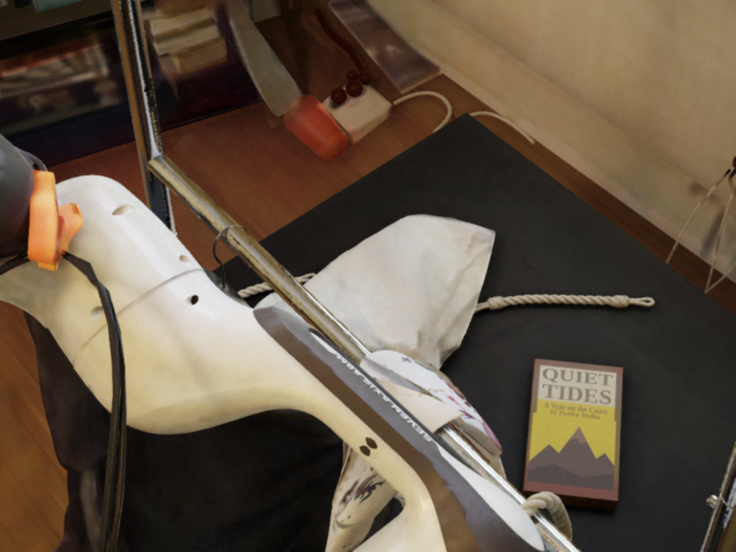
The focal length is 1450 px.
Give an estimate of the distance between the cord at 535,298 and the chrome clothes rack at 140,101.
0.65 metres
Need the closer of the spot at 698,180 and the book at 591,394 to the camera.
the book at 591,394
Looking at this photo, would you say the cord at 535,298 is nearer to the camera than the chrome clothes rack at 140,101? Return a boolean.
false
